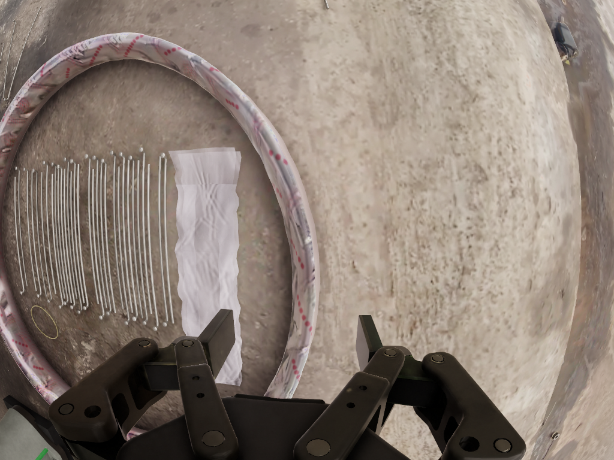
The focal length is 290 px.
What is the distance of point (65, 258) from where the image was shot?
0.832 ft

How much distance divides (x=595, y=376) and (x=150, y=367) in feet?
1.97

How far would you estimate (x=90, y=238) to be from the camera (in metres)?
0.25

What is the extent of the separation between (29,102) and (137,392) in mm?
340

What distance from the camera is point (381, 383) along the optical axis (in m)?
0.08

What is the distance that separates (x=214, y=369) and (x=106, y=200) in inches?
8.79

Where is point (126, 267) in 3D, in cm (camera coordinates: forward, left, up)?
(25.0, 17.9, -3.7)

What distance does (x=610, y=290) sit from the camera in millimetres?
254

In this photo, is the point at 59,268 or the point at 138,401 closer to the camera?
the point at 138,401

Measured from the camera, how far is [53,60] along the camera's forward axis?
0.591 feet

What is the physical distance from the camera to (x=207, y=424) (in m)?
0.06

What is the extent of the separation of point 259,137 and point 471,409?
0.628ft

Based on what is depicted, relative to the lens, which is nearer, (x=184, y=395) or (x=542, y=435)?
(x=184, y=395)

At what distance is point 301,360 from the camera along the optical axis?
0.685 feet

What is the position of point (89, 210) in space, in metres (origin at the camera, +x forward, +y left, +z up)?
(0.246, 0.226, 0.020)

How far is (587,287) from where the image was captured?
0.25 m
